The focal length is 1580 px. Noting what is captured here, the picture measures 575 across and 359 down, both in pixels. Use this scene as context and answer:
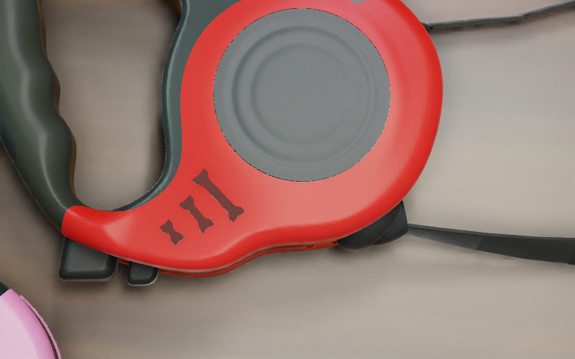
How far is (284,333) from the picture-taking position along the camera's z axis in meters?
0.43

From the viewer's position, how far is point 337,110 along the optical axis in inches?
16.17

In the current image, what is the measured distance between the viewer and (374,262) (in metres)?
0.44

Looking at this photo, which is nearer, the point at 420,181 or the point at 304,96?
the point at 304,96

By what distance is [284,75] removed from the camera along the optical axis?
1.350 ft

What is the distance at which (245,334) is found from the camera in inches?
17.11

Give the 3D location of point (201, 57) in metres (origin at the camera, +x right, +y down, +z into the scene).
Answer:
(-0.022, -0.032, 0.412)

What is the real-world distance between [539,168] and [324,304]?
0.235 ft

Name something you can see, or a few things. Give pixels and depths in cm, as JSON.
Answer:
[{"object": "red retractable leash", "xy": [277, 126], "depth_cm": 40.9}]

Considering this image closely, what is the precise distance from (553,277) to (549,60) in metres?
0.06

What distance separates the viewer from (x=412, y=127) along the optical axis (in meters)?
0.41

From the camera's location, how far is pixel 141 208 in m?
0.41

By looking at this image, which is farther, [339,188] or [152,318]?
[152,318]

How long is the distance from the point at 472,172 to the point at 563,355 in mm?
57

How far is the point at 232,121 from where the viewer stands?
1.344ft

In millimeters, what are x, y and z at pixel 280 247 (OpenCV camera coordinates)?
(-2, 18, 426)

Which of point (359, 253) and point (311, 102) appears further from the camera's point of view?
point (359, 253)

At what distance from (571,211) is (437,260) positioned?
40 millimetres
